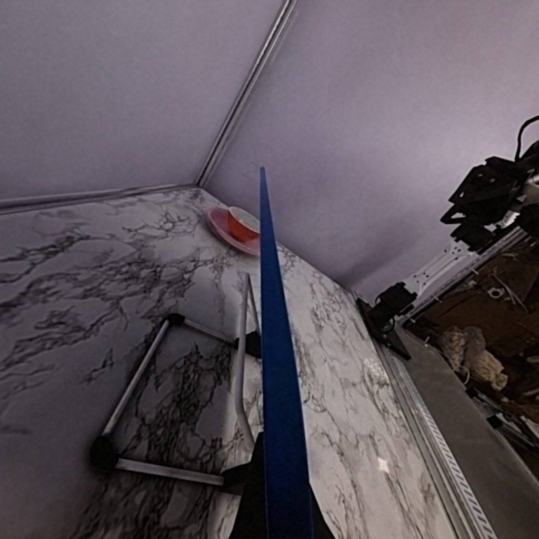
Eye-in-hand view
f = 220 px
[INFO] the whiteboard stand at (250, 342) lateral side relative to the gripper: Left
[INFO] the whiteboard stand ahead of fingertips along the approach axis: 205 mm
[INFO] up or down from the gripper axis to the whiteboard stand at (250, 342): Down
